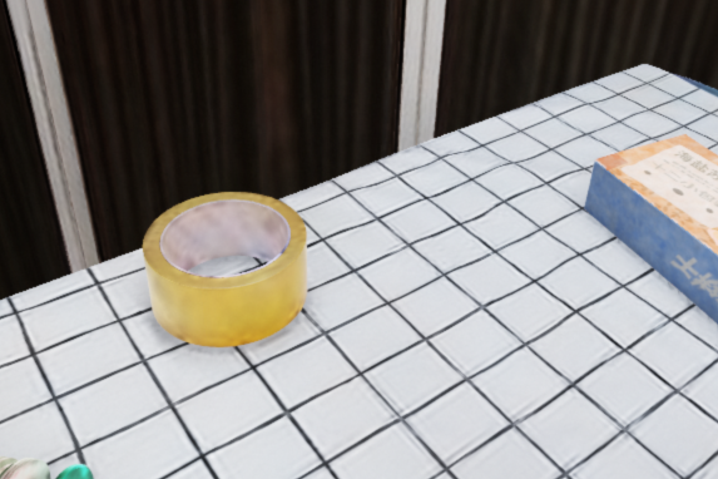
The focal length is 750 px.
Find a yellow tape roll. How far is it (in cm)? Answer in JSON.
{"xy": [217, 215], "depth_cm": 48.8}
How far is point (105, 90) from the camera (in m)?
1.124
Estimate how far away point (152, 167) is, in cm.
118.6
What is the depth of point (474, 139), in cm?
66.7
